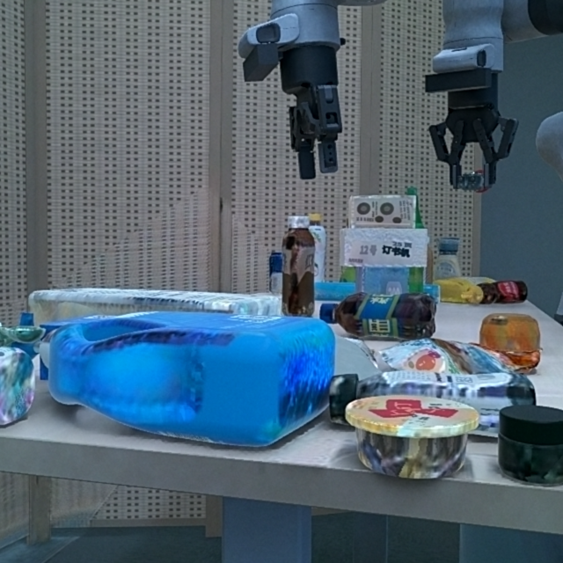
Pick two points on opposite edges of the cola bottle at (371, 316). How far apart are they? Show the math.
True size ≈ 14.2 cm
Opposite edges: (332, 316), (434, 316)
Apparent size = 434 − 332 = 102 px
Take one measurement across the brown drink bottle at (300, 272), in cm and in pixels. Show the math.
True size ≈ 5.8 cm
Opposite edges: (282, 272), (314, 272)
Apparent size = 314 − 282 = 32 px
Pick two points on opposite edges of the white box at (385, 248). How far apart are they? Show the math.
True size ≈ 13.5 cm
Opposite edges: (339, 248), (427, 248)
Apparent size = 427 − 339 = 88 px
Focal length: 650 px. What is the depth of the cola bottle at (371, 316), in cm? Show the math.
Depth = focal length × true size / apparent size = 650 × 14.2 / 102 = 90.5 cm
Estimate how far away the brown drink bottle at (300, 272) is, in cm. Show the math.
Depth = focal length × true size / apparent size = 650 × 5.8 / 32 = 117.8 cm
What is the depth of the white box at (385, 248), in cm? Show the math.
Depth = focal length × true size / apparent size = 650 × 13.5 / 88 = 99.7 cm
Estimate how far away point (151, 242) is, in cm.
191.5
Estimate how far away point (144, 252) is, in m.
1.914
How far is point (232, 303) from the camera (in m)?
0.669
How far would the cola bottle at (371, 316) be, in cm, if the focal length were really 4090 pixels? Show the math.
Depth = focal length × true size / apparent size = 4090 × 14.2 / 102 = 569.4 cm
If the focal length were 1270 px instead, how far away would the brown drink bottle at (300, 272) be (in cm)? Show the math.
Depth = focal length × true size / apparent size = 1270 × 5.8 / 32 = 230.2 cm
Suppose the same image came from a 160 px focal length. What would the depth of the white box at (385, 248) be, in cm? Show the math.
Depth = focal length × true size / apparent size = 160 × 13.5 / 88 = 24.5 cm
